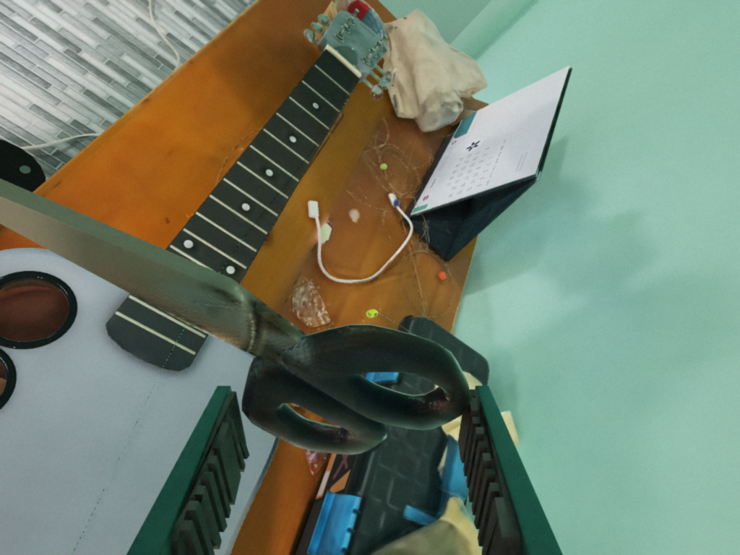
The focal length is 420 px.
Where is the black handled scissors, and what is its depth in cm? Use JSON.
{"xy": [315, 368], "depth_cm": 10.7}
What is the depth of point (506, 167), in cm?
49.3
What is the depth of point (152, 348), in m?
0.276
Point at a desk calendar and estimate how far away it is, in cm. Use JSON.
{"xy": [506, 128], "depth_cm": 56.9}
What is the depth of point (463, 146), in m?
0.621
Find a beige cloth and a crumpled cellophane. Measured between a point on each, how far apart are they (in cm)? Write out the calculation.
Beige cloth: at (439, 82), depth: about 60.9 cm
Crumpled cellophane: at (303, 301), depth: about 45.8 cm
Difference across the image: about 35.6 cm
Depth difference = 60.9 - 45.8 = 15.1 cm
Straight-line distance = sqrt(difference across the image^2 + depth difference^2) = sqrt(35.6^2 + 15.1^2) = 38.7 cm
